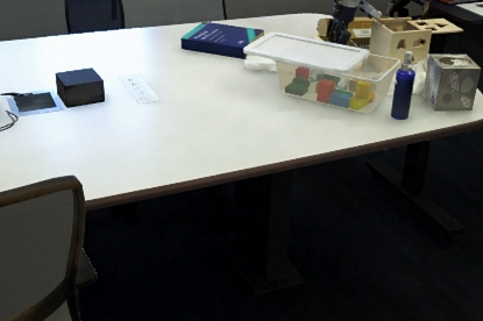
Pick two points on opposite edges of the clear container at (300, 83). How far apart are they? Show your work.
True span ≈ 33.5 cm
Opposite edges: (275, 66), (389, 87)
Span in pixels = sqrt((389 - 275)^2 + (87 - 66)^2) = 116 px
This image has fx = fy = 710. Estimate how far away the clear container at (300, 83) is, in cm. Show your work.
Distance from the camera = focal length * true span / span in pixels = 710 * 33.5 / 116 = 205.0 cm
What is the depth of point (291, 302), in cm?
244.4
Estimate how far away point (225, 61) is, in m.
2.39
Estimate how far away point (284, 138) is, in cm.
188.2
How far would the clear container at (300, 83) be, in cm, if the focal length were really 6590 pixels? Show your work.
Distance from the camera = focal length * true span / span in pixels = 6590 * 33.5 / 116 = 1903.1 cm
